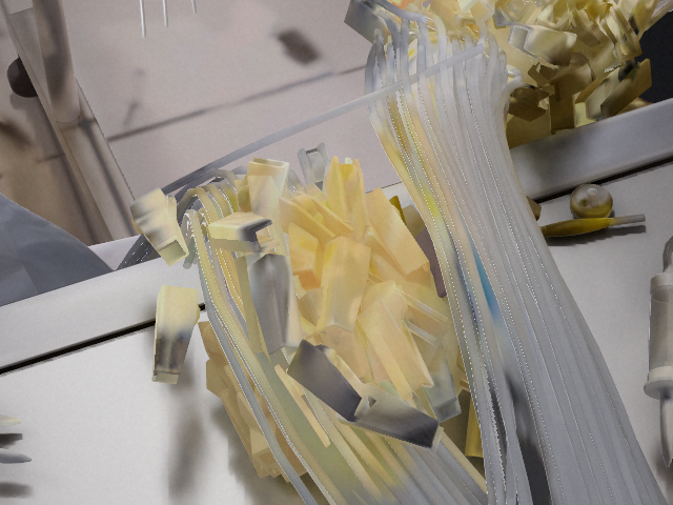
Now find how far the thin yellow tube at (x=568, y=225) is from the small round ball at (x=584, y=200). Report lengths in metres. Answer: 0.014 meters.
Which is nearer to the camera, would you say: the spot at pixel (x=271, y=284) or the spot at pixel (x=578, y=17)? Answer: The spot at pixel (x=271, y=284).
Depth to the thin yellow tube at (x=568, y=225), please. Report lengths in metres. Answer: 0.805 meters.
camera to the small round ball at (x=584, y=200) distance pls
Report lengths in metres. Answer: 0.812 meters.
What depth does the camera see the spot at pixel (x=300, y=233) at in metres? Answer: 0.735 meters.
